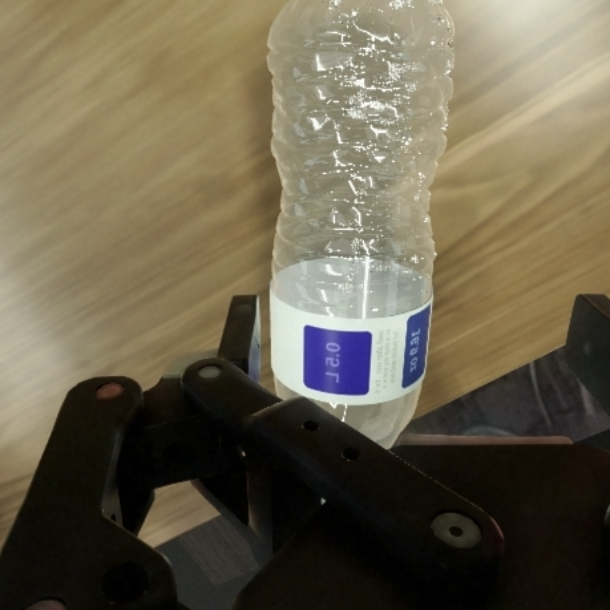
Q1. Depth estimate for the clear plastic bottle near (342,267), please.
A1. Around 19.1 cm.

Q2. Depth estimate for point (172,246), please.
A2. Around 24.9 cm.

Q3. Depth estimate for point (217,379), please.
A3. Around 11.0 cm.

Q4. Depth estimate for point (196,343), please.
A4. Around 27.0 cm.

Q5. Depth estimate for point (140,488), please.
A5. Around 11.1 cm.

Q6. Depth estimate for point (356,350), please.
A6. Around 20.2 cm.

